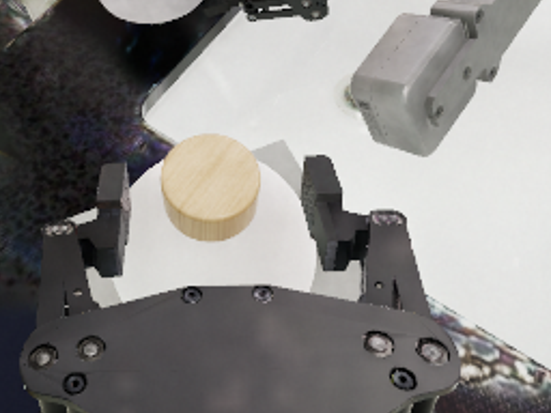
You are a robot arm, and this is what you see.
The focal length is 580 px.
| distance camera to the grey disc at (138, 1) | 14 in |
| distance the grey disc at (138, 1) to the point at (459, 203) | 12 in |
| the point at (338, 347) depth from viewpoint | 5 in |
